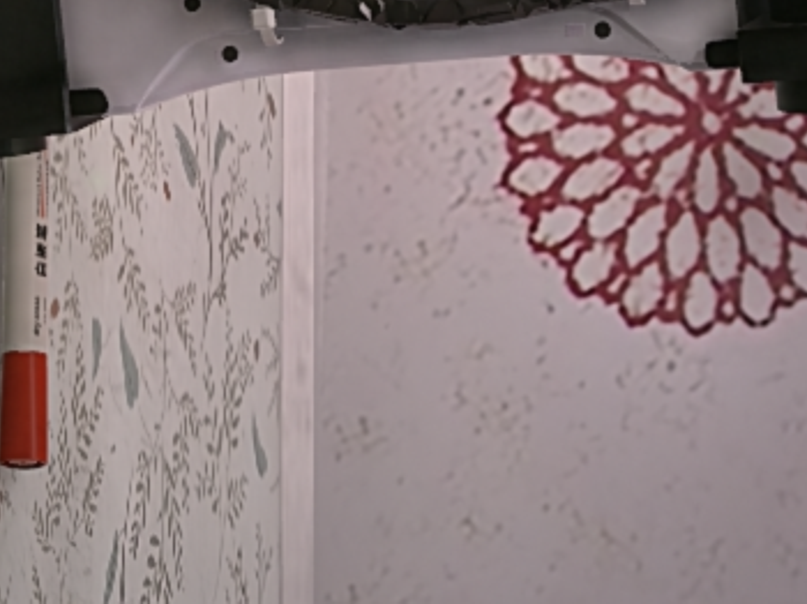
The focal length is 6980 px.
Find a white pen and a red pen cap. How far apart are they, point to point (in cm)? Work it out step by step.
White pen: at (31, 231), depth: about 240.7 cm
Red pen cap: at (28, 370), depth: about 239.2 cm
Offset in the image plane: about 4.7 cm
Depth offset = 240.7 - 239.2 = 1.5 cm
Straight-line distance = sqrt(offset in the image plane^2 + depth offset^2) = sqrt(4.7^2 + 1.5^2) = 4.9 cm
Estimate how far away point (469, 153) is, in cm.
279.3
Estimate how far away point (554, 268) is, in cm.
276.9
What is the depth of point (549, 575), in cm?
273.5
